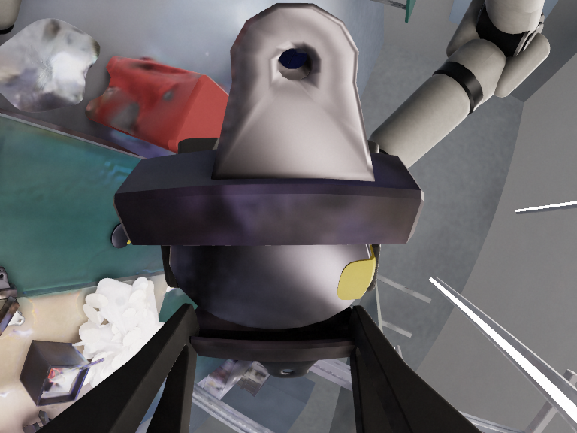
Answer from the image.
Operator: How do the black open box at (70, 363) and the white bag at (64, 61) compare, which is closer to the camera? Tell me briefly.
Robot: Should be the black open box.
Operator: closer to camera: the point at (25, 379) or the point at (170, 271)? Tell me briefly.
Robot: The point at (170, 271) is closer to the camera.
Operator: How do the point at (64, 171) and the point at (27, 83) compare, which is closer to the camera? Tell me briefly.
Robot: It's the point at (64, 171).
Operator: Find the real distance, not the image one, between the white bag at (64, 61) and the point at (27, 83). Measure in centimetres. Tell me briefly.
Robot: It comes to 10.8 cm.
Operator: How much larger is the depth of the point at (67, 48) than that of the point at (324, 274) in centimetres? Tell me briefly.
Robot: The point at (67, 48) is 40.0 cm farther back.
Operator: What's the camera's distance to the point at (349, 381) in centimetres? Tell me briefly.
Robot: Looks like 60.0 cm.
